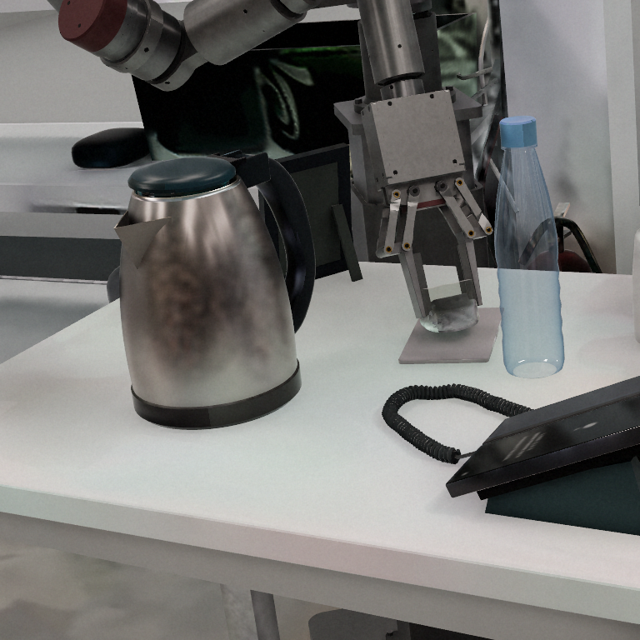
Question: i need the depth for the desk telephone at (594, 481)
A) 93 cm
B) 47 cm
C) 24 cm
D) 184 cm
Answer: A

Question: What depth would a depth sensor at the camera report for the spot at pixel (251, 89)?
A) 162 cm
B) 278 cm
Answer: B

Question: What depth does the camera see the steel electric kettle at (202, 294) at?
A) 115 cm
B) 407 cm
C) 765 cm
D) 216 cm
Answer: A

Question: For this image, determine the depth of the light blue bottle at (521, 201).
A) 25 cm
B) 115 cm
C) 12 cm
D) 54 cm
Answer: B

